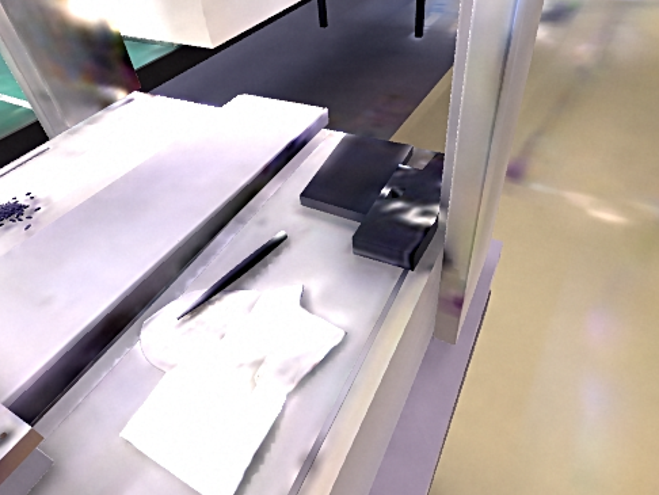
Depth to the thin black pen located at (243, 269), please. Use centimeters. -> 30.3 centimetres or so.
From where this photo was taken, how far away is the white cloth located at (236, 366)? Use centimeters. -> The depth is 25.4 centimetres.
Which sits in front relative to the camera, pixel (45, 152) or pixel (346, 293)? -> Pixel (346, 293) is nearer the lens.
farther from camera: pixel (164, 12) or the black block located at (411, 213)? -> That's pixel (164, 12).
